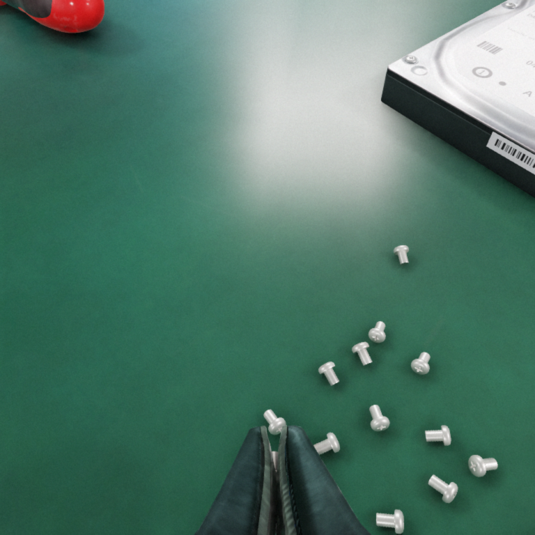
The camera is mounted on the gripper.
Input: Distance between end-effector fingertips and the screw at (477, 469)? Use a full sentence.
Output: Right now, the screw at (477, 469) is 0.062 m from the gripper tips.
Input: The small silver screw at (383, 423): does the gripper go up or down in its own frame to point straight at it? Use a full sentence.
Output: To aim directly at the small silver screw at (383, 423), the end effector must shift, in its own frame, down.
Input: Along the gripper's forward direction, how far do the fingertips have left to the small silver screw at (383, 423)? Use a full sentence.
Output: Counting only the direction the gripper points, the small silver screw at (383, 423) is ahead of the jaw tips by 0.029 m.
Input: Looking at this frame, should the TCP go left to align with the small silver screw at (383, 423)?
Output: no
